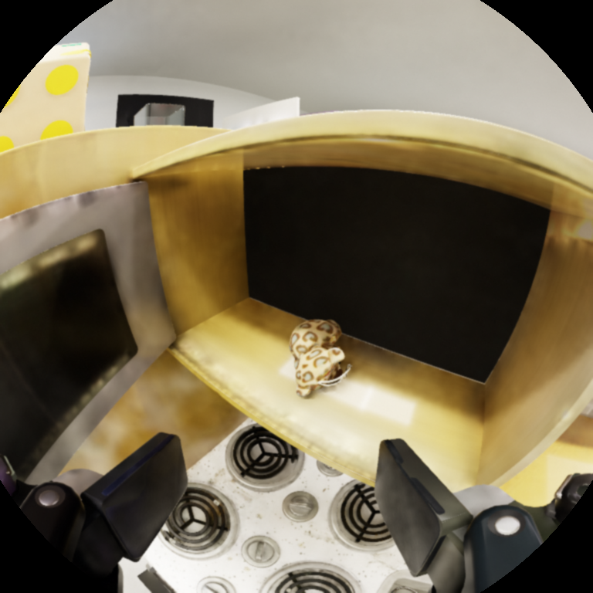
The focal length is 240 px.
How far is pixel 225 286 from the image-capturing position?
284 millimetres

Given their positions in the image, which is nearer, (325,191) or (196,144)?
(196,144)

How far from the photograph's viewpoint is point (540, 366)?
0.08 metres

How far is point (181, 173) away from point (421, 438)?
0.990 feet

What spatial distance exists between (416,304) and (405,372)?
6.4 cm

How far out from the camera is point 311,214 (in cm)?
22.3

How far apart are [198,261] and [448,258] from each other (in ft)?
0.79

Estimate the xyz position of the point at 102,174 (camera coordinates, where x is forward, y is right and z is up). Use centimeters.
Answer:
(12.9, -15.4, 9.7)

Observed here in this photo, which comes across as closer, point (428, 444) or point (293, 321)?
point (428, 444)

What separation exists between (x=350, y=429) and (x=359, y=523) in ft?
0.81

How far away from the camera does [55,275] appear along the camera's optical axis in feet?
0.30

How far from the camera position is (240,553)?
0.607 ft

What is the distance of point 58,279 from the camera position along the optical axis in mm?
94

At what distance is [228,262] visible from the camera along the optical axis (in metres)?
0.28

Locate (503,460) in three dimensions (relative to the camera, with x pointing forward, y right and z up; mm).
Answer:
(79, 121, -96)

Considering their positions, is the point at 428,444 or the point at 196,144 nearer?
the point at 196,144

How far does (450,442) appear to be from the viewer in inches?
5.06
